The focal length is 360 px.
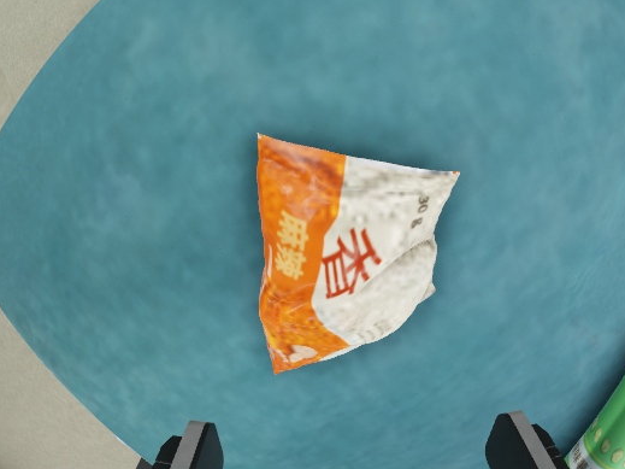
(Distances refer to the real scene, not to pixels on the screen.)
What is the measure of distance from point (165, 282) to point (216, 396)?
0.291 feet

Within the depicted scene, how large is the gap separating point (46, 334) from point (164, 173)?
0.173 meters

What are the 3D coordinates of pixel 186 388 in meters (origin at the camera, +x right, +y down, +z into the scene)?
(-0.088, 0.107, 0.225)

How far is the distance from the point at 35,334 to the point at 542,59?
15.37 inches

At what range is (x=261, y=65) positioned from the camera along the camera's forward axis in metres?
0.160

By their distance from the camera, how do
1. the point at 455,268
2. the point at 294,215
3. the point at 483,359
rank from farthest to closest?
the point at 483,359 > the point at 455,268 > the point at 294,215

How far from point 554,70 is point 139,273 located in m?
0.265

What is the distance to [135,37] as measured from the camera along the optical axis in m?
0.155

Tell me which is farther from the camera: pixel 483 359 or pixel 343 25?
pixel 483 359

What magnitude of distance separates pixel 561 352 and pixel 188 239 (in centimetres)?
26.3

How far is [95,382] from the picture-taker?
0.231 m

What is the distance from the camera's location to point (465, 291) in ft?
0.640

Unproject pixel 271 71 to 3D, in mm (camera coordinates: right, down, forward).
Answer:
(-20, -78, 161)

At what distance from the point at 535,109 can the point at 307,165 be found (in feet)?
0.418

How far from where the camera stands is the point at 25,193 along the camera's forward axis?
0.185 m

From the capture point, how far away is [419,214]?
0.483 feet

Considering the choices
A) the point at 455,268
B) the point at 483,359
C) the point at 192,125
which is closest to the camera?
the point at 192,125

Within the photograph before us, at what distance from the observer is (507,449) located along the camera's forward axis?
8.2 centimetres

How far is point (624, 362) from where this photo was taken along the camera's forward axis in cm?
21.7

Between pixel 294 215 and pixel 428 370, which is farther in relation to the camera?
pixel 428 370

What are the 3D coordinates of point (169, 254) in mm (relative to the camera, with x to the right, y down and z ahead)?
(-81, 12, 193)

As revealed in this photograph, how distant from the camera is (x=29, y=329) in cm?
22.0

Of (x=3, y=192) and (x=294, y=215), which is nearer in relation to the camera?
(x=294, y=215)
